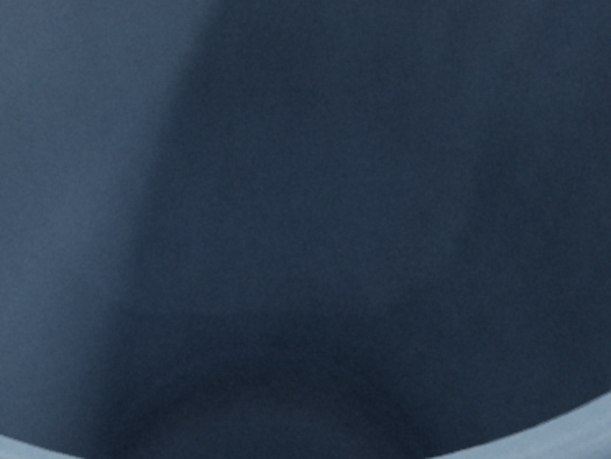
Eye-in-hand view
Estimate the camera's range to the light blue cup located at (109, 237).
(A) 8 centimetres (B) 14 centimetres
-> B
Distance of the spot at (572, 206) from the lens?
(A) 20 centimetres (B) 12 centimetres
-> B
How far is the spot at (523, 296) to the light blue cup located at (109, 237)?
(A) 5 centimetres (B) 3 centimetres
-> A
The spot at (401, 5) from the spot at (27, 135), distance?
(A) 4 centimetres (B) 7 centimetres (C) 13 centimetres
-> A
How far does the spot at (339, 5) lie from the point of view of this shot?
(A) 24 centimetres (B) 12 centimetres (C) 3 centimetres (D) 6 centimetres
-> B
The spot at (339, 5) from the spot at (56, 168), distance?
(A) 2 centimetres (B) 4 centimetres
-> B
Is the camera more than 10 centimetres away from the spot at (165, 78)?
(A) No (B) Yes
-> B
